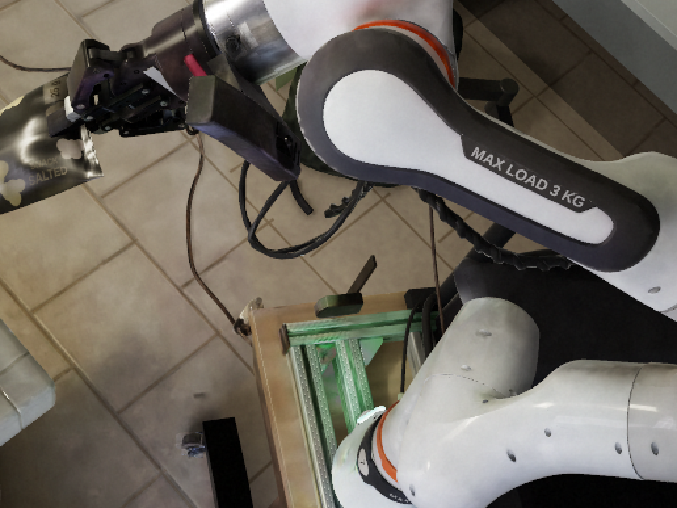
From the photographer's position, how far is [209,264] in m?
2.24

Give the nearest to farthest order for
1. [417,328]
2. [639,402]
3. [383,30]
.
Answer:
[383,30] → [639,402] → [417,328]

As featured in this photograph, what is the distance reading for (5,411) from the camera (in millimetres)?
1055

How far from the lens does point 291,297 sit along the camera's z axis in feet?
7.40

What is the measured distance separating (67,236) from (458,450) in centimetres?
148.7

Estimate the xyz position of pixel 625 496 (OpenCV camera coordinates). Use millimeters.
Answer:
(385, 326, 1259)

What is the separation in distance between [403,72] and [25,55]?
2022mm

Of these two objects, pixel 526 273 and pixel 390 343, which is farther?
pixel 390 343

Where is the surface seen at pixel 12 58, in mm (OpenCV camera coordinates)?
(-845, -507, 2356)

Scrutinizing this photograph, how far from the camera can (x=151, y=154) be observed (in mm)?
2334

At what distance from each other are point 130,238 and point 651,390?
5.203 feet

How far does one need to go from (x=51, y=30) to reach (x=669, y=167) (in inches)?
82.48

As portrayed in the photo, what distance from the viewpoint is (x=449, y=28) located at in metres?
0.68

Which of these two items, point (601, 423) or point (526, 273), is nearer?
point (601, 423)

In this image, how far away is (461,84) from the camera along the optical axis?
48.03 inches

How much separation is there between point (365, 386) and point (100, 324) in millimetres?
936

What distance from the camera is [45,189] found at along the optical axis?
76.5cm

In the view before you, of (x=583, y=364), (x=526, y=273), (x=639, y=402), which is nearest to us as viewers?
(x=639, y=402)

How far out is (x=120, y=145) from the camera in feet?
7.62

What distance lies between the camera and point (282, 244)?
91.08 inches

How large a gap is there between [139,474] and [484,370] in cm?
121.0

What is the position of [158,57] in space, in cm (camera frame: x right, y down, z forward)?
(-13.9, -15.1, 70.2)

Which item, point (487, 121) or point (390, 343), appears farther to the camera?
point (390, 343)
